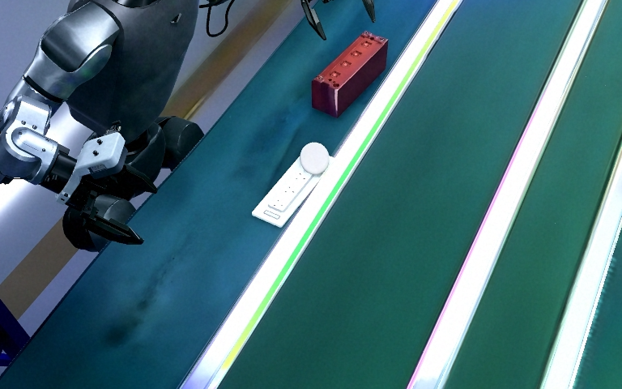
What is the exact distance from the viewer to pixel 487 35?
1.802 meters

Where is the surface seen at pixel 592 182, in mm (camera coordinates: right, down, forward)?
(472, -20, 1516)

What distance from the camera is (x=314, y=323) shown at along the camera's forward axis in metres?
1.307

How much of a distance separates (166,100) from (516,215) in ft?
1.975

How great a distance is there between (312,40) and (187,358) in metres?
0.761

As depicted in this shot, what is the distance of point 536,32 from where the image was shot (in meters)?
1.811

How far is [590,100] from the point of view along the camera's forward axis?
1.664 meters

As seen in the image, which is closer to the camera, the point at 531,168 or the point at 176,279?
the point at 176,279

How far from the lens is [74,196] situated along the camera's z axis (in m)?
1.116

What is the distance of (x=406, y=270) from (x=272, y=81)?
500 millimetres

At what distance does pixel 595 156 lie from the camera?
156.1 centimetres

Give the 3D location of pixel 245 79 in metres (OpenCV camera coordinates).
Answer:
(-0.207, -0.366, 2.867)

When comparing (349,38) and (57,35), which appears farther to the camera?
(349,38)

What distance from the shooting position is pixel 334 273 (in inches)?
54.05

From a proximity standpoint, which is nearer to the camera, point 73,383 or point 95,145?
point 95,145

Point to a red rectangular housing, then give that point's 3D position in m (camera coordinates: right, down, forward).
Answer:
(344, 75), at (0.059, -0.209, 1.596)

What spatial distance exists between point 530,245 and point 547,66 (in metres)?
0.468

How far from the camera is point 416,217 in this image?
4.775 ft
